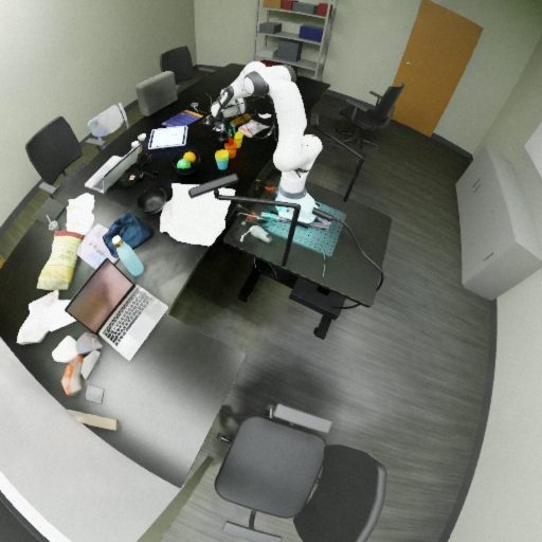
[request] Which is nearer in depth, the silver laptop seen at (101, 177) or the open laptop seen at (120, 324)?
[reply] open laptop
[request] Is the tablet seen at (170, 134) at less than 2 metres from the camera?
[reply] Yes.
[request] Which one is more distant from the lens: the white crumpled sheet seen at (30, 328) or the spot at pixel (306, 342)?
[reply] spot at pixel (306, 342)
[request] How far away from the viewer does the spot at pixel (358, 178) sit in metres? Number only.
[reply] 2.66
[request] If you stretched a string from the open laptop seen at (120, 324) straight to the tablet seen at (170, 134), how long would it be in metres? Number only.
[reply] 1.29
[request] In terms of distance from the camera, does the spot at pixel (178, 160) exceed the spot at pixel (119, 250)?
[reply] Yes.
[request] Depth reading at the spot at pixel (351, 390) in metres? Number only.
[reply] 1.66
